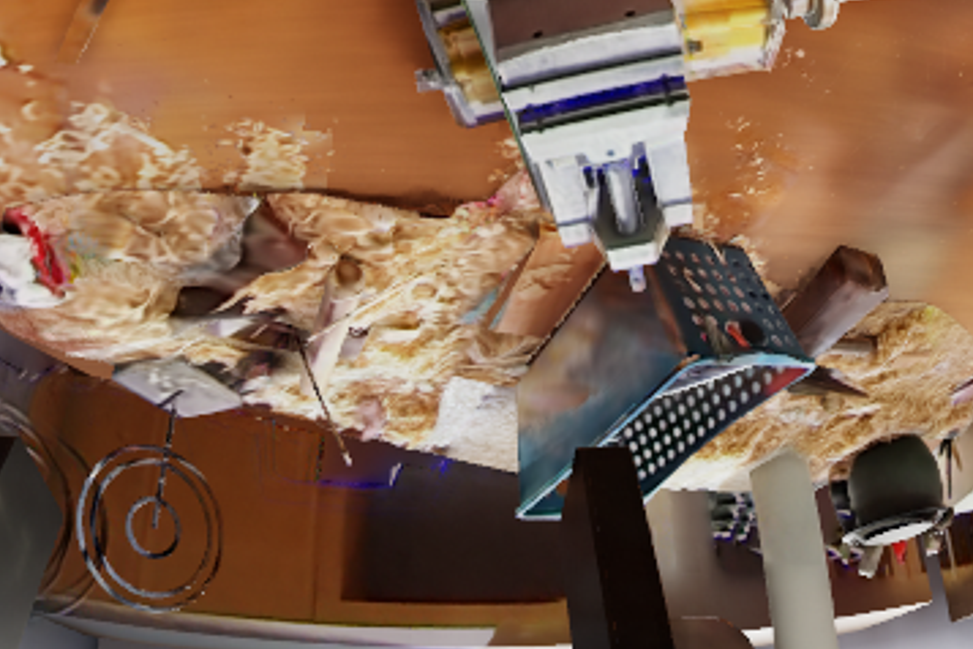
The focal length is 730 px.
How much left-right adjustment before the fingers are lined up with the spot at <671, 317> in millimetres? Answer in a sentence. With respect to the gripper tips, the lateral displacement of the spot at <671, 317> is 190 mm right.
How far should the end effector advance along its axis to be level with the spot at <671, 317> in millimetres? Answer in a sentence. Along the tool axis, the spot at <671, 317> sits beyond the tool tip by 287 mm.
